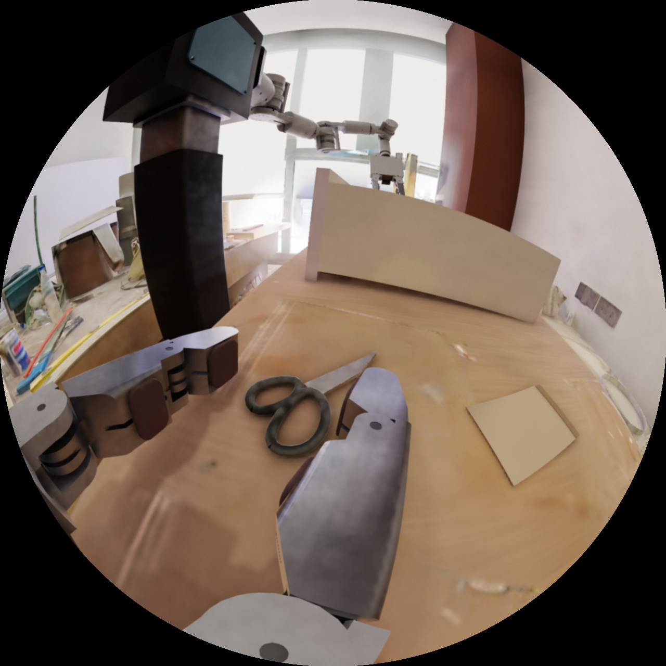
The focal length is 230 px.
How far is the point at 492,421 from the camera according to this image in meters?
0.155

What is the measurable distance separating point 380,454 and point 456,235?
1.131 ft

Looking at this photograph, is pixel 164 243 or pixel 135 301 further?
pixel 135 301

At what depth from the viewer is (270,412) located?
0.500ft

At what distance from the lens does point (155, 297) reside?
37.8cm

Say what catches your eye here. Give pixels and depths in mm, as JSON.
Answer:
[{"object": "scissors", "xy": [329, 379], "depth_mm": 186}, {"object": "long box", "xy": [407, 254], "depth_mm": 329}, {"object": "beige flat square", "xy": [527, 416], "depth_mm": 156}]

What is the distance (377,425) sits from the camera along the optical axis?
0.083m

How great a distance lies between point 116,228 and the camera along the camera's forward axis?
2.590ft

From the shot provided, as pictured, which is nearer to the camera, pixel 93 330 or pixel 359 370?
pixel 359 370

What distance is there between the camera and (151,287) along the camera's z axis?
366 mm

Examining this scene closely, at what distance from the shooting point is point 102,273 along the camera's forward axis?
0.769 metres

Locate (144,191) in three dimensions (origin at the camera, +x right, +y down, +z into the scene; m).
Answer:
(-0.336, -0.253, 0.257)

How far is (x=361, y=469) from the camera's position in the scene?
0.060 meters

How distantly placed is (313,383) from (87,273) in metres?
1.393

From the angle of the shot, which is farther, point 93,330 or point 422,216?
point 93,330

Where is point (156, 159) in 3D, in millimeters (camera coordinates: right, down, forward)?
(-298, -292, 226)

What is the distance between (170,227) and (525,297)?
2.127 feet

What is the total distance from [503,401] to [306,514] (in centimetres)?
21.7
